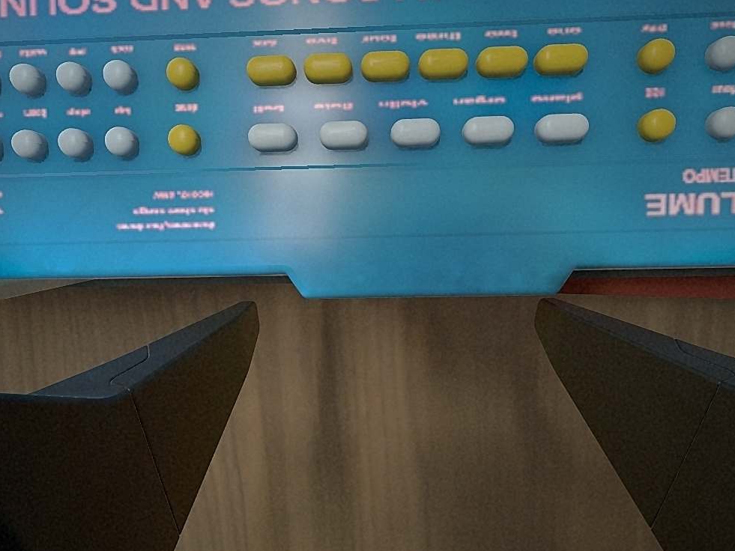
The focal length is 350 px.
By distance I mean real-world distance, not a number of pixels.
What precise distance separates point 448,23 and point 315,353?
0.139 metres

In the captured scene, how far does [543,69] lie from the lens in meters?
0.076

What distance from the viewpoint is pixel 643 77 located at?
0.253 feet

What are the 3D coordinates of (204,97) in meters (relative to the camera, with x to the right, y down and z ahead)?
(-0.038, -0.041, 0.081)

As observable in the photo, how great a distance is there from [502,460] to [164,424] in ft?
0.534

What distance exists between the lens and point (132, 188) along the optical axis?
0.267 feet

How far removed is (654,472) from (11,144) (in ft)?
0.520

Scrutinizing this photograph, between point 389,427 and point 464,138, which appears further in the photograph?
point 389,427

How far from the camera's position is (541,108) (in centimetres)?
7.8

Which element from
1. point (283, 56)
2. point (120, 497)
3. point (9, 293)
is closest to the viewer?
point (120, 497)

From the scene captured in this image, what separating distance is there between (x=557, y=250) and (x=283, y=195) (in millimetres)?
64

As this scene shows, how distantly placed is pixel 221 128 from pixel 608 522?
23.9 centimetres

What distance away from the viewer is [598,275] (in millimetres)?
109

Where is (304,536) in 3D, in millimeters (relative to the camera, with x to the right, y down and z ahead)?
(-33, 135, 181)

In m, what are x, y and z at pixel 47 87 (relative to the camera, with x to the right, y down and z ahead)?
(-0.075, -0.044, 0.082)

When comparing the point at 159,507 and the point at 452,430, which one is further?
the point at 452,430

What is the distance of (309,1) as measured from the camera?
7.9cm

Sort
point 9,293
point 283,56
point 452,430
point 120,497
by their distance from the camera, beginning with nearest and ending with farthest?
1. point 120,497
2. point 283,56
3. point 9,293
4. point 452,430

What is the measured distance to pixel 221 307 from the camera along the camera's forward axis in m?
0.170

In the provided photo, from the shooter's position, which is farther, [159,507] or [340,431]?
[340,431]

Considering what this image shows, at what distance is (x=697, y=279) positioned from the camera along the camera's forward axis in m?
0.126

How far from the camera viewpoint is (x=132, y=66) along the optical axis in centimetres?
8.1

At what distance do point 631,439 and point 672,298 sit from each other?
0.407ft
